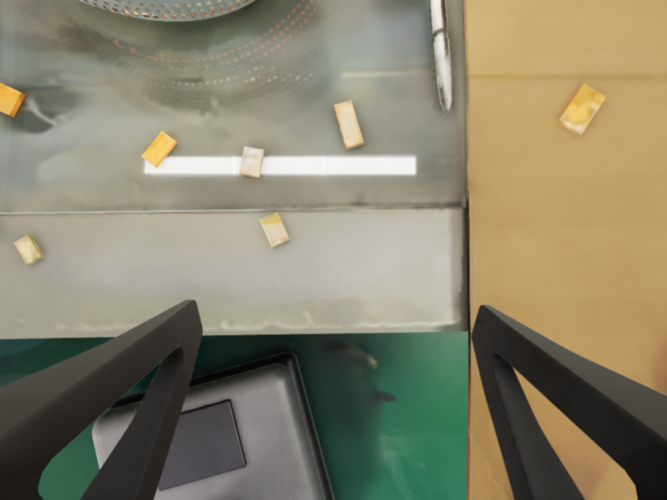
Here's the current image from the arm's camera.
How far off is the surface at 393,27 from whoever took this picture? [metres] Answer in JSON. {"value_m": 0.232}
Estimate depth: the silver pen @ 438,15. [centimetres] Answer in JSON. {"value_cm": 22.3}
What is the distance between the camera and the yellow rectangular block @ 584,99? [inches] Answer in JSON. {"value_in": 8.6}
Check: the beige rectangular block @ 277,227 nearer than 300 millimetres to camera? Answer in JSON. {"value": true}
